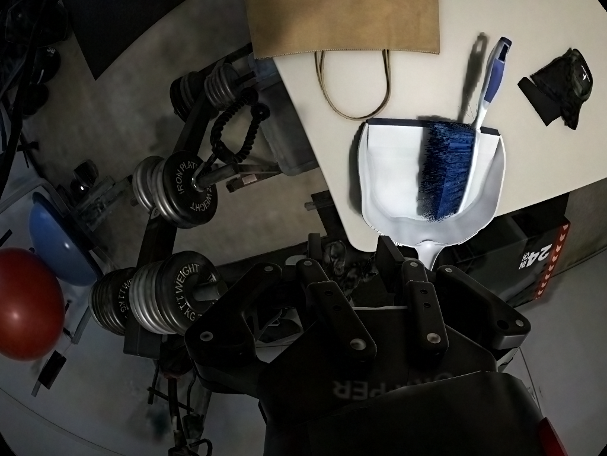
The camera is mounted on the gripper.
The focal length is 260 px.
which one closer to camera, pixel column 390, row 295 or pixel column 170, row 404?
pixel column 170, row 404
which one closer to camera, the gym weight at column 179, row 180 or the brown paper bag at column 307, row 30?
the brown paper bag
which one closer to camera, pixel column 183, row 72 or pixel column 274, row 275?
pixel column 274, row 275
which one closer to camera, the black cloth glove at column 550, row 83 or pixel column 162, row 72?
the black cloth glove at column 550, row 83
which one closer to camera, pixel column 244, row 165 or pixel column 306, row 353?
pixel column 306, row 353
